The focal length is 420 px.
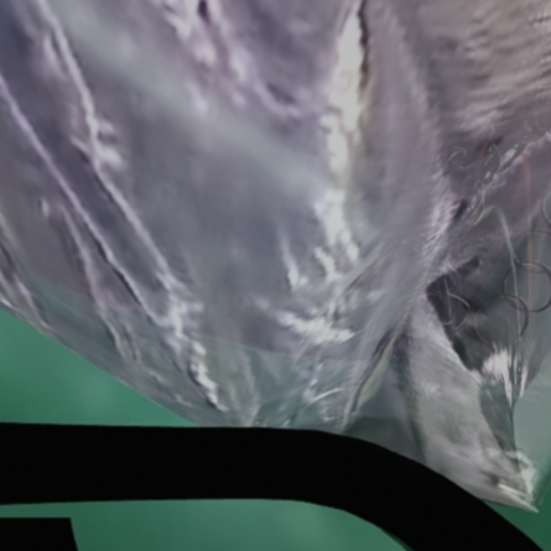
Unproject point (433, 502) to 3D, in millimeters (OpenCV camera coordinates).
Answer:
(7, 10, 18)

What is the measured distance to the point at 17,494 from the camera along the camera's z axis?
0.048 feet

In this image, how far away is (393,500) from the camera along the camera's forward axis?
1.8cm

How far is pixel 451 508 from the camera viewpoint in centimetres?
1.7

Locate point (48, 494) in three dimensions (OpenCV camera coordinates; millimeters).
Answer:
(-9, 9, 15)

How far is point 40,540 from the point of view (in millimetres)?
13

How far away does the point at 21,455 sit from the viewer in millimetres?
16

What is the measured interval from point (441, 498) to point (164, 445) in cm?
1.2

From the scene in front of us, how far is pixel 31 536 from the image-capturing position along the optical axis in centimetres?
1.3

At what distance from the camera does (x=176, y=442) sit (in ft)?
0.057

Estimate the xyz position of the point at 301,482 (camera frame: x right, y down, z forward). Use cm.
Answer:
(0.1, 0.9, 1.8)

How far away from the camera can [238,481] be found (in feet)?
0.057

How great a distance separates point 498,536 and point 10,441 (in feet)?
0.061

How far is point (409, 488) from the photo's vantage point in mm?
18
